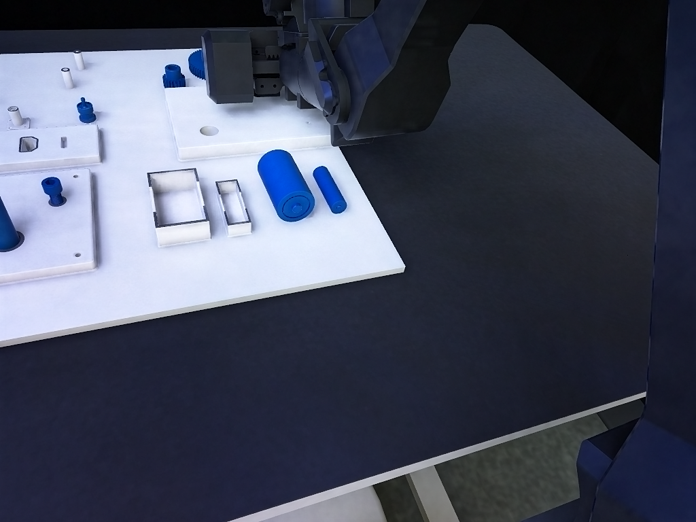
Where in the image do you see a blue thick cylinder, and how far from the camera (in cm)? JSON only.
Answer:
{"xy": [289, 199], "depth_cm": 41.0}

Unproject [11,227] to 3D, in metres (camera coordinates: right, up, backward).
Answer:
(-0.231, 0.023, -0.356)

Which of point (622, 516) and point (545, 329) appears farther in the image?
point (545, 329)

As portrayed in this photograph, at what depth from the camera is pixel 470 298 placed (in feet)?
1.34

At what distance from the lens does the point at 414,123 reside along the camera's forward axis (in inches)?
13.77

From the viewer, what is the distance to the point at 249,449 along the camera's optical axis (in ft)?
0.99

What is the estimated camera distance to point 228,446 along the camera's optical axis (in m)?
0.30

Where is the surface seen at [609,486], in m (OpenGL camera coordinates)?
(0.093, -0.080, -0.184)

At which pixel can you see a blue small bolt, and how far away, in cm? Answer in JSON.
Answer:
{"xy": [49, 185], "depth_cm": 38.2}

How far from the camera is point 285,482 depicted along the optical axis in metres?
0.29

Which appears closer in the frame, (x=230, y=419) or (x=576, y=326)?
(x=230, y=419)

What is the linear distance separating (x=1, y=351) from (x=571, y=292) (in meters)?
0.41

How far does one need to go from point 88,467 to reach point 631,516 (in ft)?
0.87

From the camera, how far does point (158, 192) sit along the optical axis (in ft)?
1.42

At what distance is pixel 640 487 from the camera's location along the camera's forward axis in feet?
0.57

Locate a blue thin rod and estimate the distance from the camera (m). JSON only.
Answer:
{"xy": [336, 197], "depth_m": 0.436}

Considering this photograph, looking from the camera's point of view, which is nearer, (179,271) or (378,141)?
(179,271)

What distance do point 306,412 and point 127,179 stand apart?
0.26m

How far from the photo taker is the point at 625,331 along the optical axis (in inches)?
15.93

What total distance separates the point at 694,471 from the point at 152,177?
0.40m
